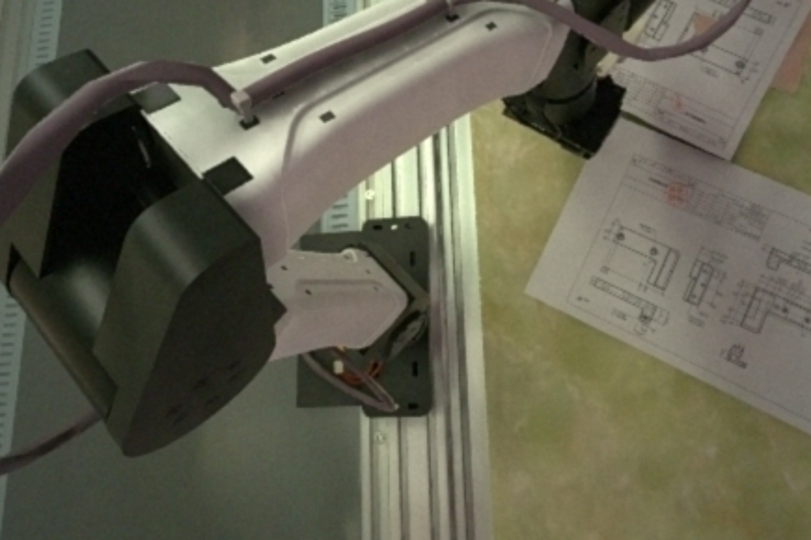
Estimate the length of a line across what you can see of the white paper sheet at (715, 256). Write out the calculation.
True size ≈ 20.9 cm
Edges: (671, 364), (751, 171)
Size in the image = √((751 - 671)² + (364 - 171)²) = 209 px
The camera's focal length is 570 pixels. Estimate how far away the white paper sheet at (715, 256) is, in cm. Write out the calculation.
Depth = focal length × true size / size in the image = 570 × 20.9 / 209 = 57.0 cm
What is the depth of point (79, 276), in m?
0.204
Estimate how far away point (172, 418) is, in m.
0.211
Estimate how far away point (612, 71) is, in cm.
62.1
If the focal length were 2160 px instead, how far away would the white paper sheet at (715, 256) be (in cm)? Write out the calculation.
Depth = focal length × true size / size in the image = 2160 × 20.9 / 209 = 216.0 cm
